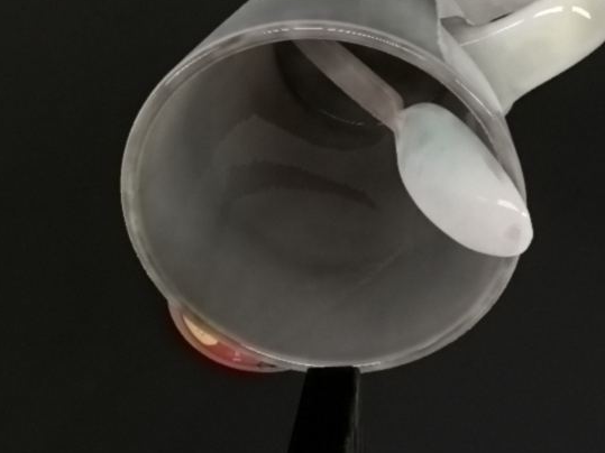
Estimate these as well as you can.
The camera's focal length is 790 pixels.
Operator: For this image, determine the depth of the white spoon located at (460, 167). Measure in millimetres. Don't use digits.
Robot: one hundred sixty-one millimetres
Operator: What's the distance to the spot at pixel (7, 24) from the camera position? Measure in millimetres. Don't use digits.
Robot: two hundred ninety-five millimetres
Operator: Is the spot at pixel (593, 234) nearer than 500 millimetres to the camera or not?
Robot: yes
